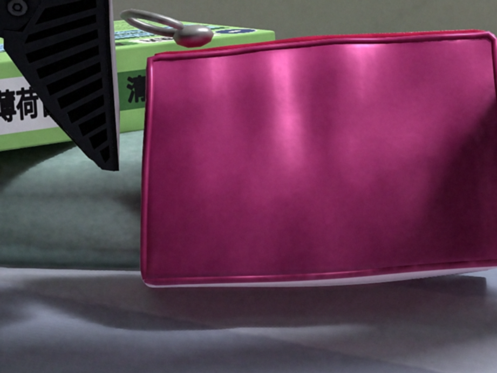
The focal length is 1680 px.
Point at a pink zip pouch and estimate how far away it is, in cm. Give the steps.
Pixel: (421, 194)
Edge pixels: (321, 35), (331, 285)
Span in the image = sqrt((331 - 321)^2 + (285 - 35)^2) = 250 px
Real span: about 6.8 cm
Distance from the camera = focal length * real span / span in the image = 1680 * 6.8 / 250 = 45.7 cm
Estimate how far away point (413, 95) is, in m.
0.436
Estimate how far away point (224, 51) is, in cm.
44.0
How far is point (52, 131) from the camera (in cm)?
47.3
